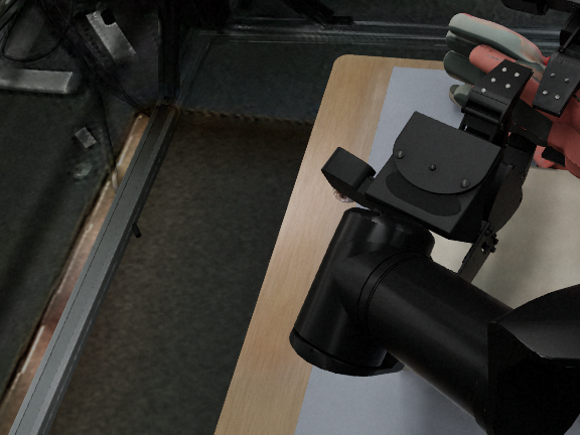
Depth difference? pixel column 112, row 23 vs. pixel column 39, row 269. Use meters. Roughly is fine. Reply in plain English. My estimate is 0.4 m.
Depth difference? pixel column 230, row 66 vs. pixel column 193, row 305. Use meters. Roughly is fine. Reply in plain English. My estimate is 0.4 m.
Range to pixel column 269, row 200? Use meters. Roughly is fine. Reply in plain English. Roughly 2.0 m from the viewpoint.
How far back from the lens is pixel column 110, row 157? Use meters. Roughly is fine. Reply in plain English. Approximately 2.1 m.
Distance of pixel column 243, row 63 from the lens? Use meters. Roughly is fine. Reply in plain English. That's 2.3 m.
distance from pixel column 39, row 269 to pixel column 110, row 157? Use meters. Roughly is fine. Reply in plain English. My estimate is 0.3 m.
